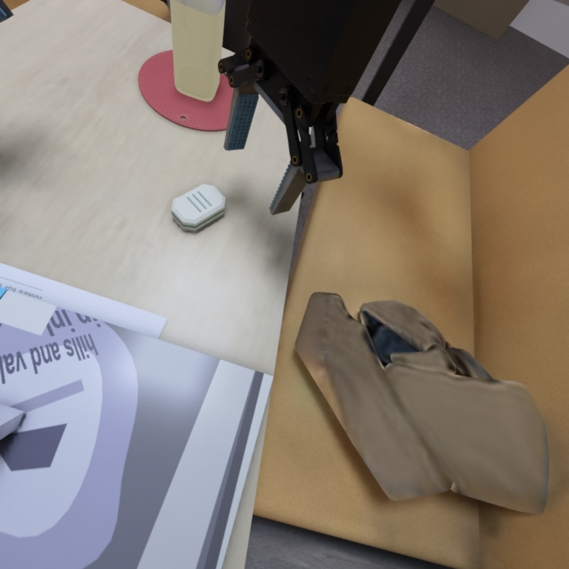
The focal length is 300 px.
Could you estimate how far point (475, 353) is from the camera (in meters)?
0.790

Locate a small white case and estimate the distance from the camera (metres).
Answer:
(184, 211), 0.360 metres

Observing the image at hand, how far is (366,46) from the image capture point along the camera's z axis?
7.72 inches

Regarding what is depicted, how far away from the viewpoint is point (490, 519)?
60.9 centimetres

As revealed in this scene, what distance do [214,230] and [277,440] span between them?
1.424 ft

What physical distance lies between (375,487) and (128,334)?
1.907 ft

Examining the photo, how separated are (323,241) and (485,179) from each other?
0.660 m

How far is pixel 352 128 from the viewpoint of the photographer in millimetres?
1030

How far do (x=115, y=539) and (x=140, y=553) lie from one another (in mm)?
22

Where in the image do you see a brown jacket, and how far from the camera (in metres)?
(474, 429), 0.565 metres

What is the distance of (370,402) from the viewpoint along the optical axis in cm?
55.8

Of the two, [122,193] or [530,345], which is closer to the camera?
[122,193]

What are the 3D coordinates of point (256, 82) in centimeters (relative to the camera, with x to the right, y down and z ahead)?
(-2.4, -17.2, 25.5)

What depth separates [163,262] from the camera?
1.159ft

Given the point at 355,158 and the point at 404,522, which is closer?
the point at 404,522

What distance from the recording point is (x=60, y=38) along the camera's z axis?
1.443 feet

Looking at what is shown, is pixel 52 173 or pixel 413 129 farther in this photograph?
pixel 413 129

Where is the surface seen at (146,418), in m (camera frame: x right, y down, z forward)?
(-0.124, 0.120, 0.269)

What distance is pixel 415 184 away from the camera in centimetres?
100.2
